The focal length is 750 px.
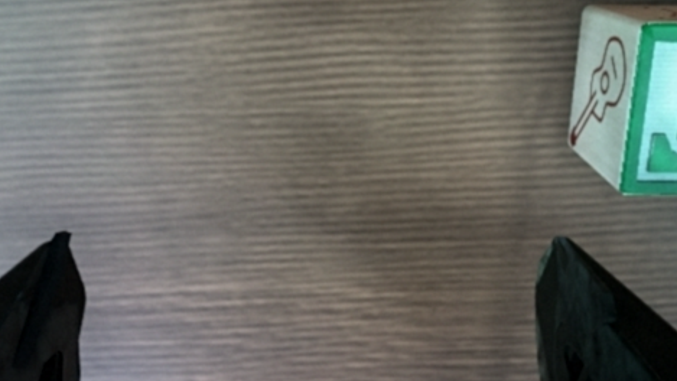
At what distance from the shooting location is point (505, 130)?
6.26 inches

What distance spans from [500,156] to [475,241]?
2.0 centimetres

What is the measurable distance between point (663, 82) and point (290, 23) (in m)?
0.070

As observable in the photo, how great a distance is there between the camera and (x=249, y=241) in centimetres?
16.7

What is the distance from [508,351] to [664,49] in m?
0.081

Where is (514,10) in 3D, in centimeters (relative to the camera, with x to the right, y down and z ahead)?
(3.5, -3.6, 15.1)

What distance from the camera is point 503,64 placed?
154mm

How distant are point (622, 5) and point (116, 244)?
11.8 centimetres

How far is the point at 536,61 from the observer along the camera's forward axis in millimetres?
154

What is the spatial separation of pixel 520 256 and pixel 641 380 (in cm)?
9.2

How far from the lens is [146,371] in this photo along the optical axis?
0.178 meters

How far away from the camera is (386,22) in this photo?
0.496ft

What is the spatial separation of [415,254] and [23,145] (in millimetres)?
88

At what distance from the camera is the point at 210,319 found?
17.3 cm

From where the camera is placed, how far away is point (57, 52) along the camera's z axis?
0.500 feet

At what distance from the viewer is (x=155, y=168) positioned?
0.161 metres

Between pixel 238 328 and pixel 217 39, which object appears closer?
pixel 217 39

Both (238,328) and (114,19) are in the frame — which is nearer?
(114,19)

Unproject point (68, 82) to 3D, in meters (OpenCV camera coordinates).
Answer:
(-0.056, -0.022, 0.155)

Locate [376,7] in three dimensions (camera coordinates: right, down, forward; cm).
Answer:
(0.8, -3.7, 15.0)
